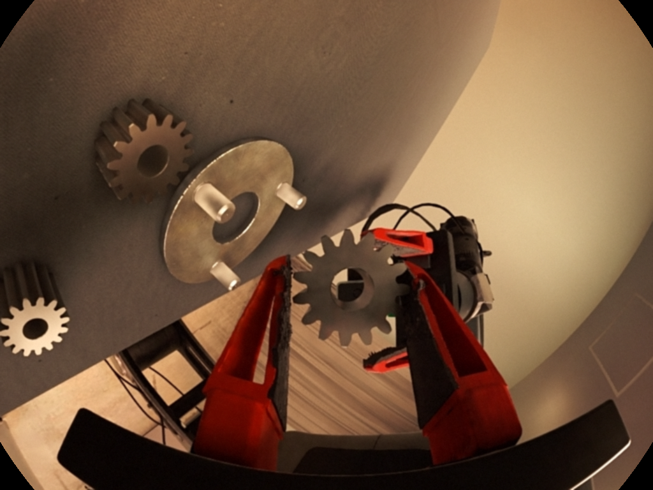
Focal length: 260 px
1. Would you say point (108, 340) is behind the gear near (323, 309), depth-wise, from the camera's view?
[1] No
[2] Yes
2
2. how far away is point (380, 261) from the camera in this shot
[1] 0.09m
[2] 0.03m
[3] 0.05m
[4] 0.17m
1
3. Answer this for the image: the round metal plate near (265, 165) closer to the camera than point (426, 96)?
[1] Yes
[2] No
1
